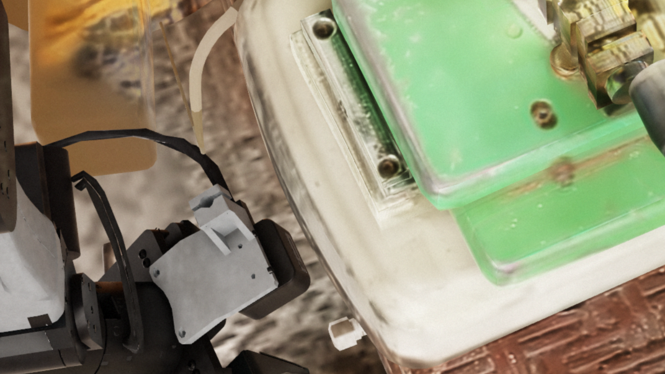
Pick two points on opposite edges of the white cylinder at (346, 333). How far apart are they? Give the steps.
Real span: about 1.9 cm
Edge pixels: (341, 318), (352, 346)
Span in the image = sqrt((352 - 341)^2 + (346 - 318)^2) = 30 px
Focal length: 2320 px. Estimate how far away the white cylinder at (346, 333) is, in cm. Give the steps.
Depth = focal length * real span / span in the image = 2320 * 1.9 / 30 = 146.9 cm
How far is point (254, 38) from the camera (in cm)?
108.0
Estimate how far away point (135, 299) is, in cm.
125.8
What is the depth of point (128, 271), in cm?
126.1
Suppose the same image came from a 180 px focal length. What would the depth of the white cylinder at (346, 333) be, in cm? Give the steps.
Depth = focal length * real span / span in the image = 180 * 1.9 / 30 = 11.4 cm
